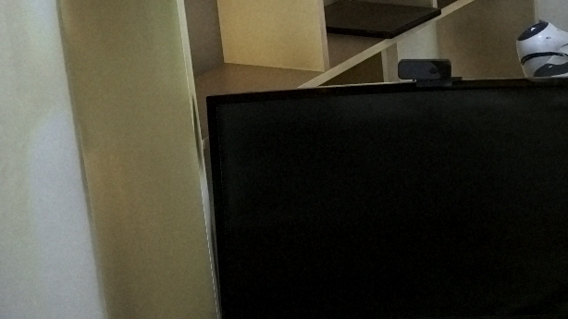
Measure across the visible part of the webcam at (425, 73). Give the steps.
Physical size ≈ 8.8 cm
Edge pixels: (397, 73), (451, 73)
Apparent size = 451 - 397 = 54 px
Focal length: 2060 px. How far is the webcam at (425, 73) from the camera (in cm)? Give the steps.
Depth = focal length × physical size / apparent size = 2060 × 8.8 / 54 = 335.7 cm
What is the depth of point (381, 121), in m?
3.421
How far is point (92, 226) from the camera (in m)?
3.645
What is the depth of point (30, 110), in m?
3.464
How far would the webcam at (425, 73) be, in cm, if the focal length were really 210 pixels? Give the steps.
Depth = focal length × physical size / apparent size = 210 × 8.8 / 54 = 34.2 cm
